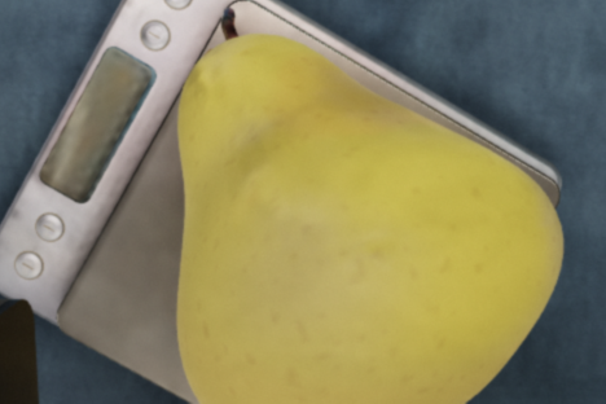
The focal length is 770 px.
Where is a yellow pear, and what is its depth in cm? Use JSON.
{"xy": [293, 203], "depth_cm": 13.0}
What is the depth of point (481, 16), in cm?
20.7
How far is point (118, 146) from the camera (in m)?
0.201
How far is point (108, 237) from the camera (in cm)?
19.8
